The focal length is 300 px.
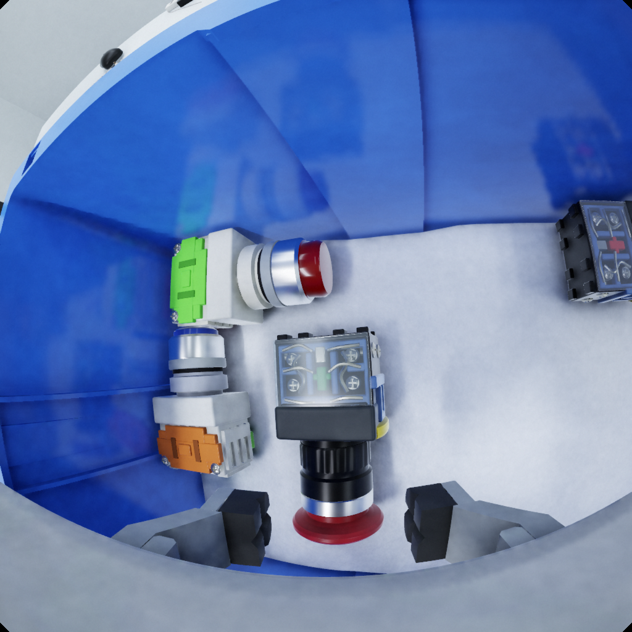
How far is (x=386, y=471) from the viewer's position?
0.386 feet

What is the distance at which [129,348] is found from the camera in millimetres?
118

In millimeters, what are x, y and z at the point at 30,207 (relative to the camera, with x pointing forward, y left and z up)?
(71, 105, 40)

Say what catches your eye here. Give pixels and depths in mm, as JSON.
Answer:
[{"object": "red push button", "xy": [315, 403], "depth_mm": 101}]

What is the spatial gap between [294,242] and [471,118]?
77 millimetres

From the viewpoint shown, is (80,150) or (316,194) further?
(316,194)

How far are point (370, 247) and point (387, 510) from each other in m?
0.119

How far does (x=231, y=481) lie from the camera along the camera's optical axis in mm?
141

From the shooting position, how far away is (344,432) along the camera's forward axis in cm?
9.6

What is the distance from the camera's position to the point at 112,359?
0.109 m

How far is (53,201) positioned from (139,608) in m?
0.123

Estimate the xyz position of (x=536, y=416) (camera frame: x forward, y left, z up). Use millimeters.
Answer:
(99, -92, -42)

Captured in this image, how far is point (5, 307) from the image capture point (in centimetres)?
6.4

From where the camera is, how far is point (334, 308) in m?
0.132

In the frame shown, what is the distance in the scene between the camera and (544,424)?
97 mm

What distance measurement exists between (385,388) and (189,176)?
10.8cm

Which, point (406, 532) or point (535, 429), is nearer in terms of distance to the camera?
point (406, 532)

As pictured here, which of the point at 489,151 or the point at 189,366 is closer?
the point at 489,151
